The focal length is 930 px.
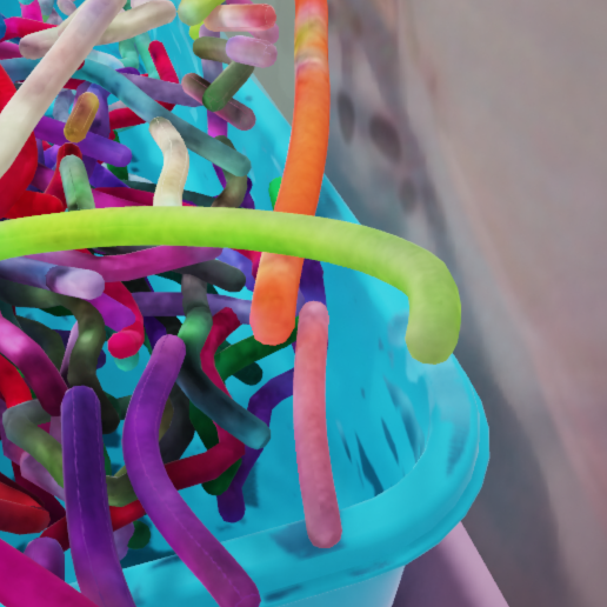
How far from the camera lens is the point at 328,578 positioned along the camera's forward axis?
177 mm

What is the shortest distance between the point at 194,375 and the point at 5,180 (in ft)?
0.181

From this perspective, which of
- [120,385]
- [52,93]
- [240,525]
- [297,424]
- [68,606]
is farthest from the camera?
[120,385]

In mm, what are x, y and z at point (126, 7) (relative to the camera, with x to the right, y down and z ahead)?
(-70, -118, 371)

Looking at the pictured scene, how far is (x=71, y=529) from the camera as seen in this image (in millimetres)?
140

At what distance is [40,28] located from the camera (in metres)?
0.285

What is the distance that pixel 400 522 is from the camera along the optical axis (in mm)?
181

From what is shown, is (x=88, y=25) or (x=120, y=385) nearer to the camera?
(x=88, y=25)

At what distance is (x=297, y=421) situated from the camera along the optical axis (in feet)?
0.548

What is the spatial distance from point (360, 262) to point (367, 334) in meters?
0.099

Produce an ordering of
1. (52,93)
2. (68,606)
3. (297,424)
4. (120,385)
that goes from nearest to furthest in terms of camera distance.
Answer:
1. (68,606)
2. (297,424)
3. (52,93)
4. (120,385)

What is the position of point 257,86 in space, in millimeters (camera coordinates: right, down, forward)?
(-16, -75, 322)

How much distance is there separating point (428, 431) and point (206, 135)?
105 mm

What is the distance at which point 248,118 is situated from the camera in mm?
236

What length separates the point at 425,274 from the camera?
0.134 meters

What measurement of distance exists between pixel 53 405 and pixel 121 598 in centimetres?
6.0

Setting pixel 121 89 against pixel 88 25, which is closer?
pixel 88 25

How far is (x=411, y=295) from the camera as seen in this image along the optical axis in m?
0.134

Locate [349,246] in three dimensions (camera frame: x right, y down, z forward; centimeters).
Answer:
(0.7, -0.9, 14.6)

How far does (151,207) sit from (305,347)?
0.130 ft

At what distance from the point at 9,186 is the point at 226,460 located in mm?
71

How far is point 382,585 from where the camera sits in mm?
213

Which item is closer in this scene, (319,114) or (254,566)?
(254,566)
